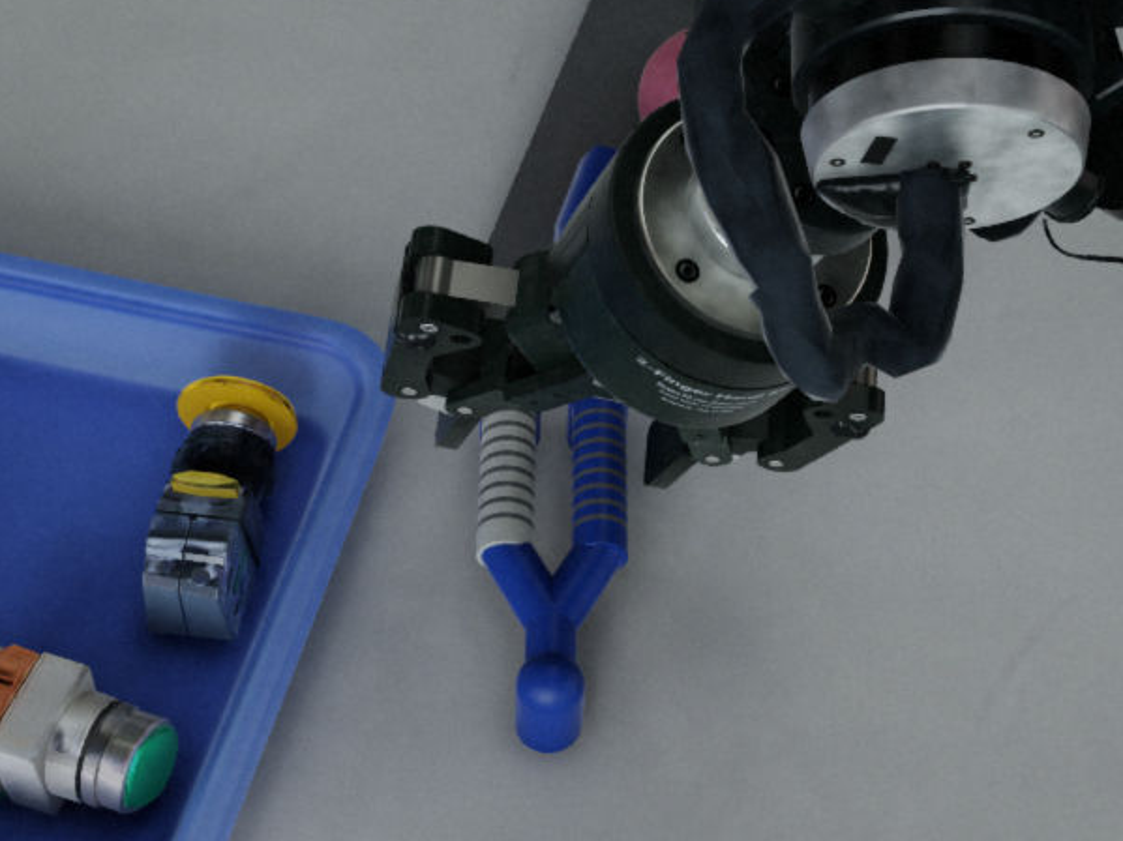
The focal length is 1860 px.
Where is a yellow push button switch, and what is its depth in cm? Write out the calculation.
Location: (203, 600)
Opposite edges: (188, 634), (245, 378)
Apparent size = sqrt((245 - 188)^2 + (634 - 378)^2) = 262 px
Physical size: about 8.2 cm
Depth = focal length * physical size / apparent size = 1860 * 8.2 / 262 = 58.2 cm
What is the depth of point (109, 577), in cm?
59.4
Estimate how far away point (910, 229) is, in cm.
35.0
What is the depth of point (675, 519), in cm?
63.1
